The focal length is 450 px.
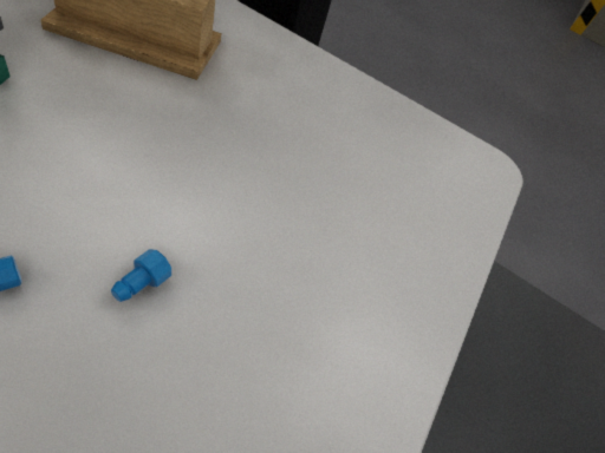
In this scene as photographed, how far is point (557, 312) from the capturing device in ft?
4.618

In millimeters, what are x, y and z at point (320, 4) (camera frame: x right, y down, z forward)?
(41, -496, 1008)

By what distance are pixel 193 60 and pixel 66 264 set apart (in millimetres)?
239

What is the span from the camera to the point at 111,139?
366 mm

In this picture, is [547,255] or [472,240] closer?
[472,240]

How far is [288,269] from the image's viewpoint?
0.332 meters

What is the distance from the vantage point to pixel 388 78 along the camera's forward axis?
1969 mm

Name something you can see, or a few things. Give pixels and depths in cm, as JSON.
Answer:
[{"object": "large rivet", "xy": [157, 270], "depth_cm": 28.5}]

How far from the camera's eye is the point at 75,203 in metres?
0.322

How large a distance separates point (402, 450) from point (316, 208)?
188 millimetres

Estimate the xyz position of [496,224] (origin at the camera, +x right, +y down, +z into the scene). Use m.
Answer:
(0.179, -0.002, 0.417)

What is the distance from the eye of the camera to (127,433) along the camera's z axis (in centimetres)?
24.4

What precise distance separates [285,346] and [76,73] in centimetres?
30.5

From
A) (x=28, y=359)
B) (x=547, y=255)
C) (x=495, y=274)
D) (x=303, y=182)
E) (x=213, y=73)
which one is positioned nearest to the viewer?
(x=28, y=359)

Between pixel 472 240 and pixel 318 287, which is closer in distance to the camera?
pixel 318 287

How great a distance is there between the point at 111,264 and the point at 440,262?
0.250 m

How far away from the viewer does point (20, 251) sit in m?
0.291

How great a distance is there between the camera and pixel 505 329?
1.320 metres
